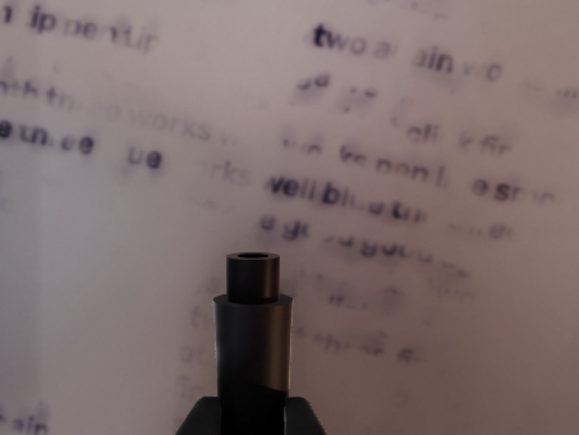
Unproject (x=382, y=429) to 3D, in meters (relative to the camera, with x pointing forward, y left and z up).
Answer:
(0.146, -0.018, -0.040)

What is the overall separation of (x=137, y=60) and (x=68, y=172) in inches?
0.97

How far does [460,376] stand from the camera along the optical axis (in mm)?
146

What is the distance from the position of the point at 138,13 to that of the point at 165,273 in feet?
0.16

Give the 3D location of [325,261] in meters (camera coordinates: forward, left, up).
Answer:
(0.144, -0.007, -0.008)

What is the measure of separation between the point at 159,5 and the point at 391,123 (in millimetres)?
48

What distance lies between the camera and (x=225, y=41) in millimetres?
142

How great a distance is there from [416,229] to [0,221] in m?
0.08

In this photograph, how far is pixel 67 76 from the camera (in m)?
0.14

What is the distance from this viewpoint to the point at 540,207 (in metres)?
0.14

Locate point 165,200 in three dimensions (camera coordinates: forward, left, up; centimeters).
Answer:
(14.3, 2.3, 0.3)

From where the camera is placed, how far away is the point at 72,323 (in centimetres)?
14.5

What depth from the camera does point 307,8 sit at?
14.1 cm

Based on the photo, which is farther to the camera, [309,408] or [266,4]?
[266,4]

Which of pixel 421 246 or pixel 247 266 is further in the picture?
pixel 421 246

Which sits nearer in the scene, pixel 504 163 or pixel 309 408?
pixel 309 408

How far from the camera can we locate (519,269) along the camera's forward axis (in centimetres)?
14.5

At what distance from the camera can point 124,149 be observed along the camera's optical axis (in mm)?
143

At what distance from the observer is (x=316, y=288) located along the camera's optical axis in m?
0.14

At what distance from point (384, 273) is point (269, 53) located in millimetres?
46

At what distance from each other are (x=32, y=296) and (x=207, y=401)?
5.7 centimetres
